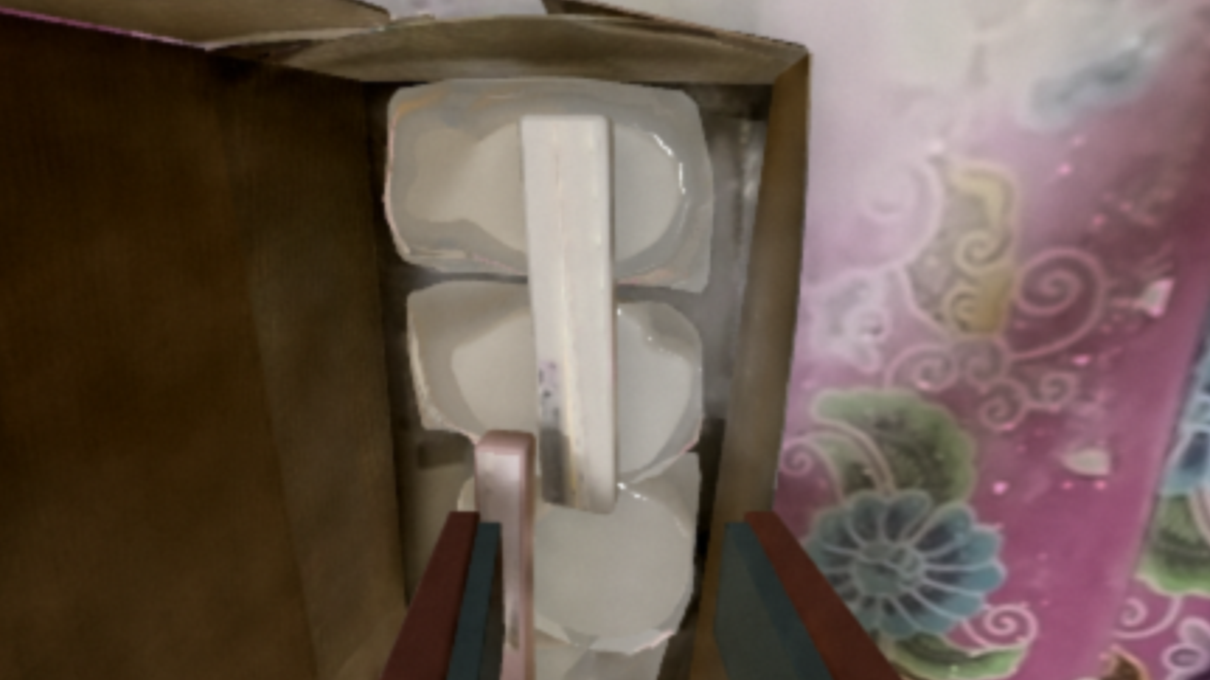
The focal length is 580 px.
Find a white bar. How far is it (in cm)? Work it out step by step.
Position in the image: (579, 344)
Endpoints: (565, 112), (572, 508)
Size in the image = √((572 - 565)² + (508 - 112)²) = 396 px
Real size ≈ 9.5 cm
Distance from the camera = focal length × real size / size in the image = 580 × 9.5 / 396 = 13.9 cm
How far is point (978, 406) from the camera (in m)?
0.145
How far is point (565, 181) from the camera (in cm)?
12.3
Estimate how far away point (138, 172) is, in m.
0.102
